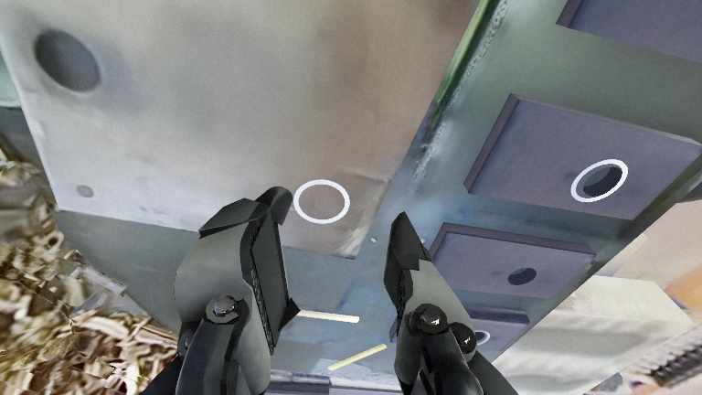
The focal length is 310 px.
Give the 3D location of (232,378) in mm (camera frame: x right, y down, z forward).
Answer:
(-25, 39, 66)

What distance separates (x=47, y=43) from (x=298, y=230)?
0.374ft

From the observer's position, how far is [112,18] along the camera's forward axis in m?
0.10

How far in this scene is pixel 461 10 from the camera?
0.326ft

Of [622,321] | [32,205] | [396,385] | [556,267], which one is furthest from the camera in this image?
[622,321]

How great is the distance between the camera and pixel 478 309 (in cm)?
24.1

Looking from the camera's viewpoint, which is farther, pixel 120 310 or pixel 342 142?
pixel 120 310

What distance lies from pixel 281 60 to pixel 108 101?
0.219ft

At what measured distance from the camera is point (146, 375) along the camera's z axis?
0.24 metres

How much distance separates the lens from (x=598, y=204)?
168 millimetres

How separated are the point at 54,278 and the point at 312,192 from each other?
0.16 m

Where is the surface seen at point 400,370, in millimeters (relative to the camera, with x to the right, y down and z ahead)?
(16, 54, 96)

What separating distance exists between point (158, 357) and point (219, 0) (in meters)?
0.27

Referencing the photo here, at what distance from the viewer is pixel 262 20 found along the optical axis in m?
0.10

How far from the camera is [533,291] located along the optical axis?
21.7 cm

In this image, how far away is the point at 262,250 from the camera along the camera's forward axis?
9.3 centimetres

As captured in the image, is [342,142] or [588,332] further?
[588,332]
